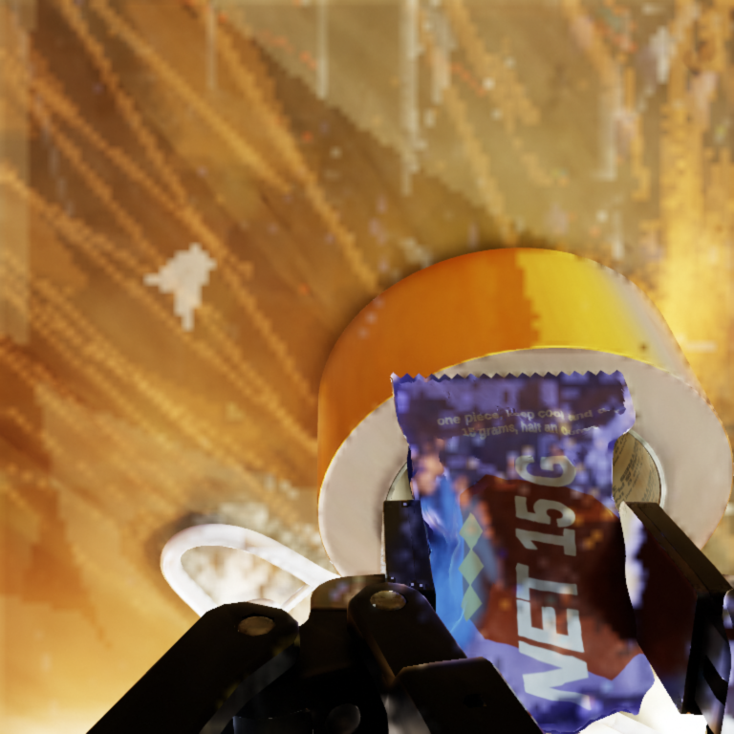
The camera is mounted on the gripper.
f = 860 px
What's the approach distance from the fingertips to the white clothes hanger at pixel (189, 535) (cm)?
Around 12.9 cm forward.
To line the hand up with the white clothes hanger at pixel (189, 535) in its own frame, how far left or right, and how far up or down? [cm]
You'd move 9.0 cm left and 5.7 cm down.
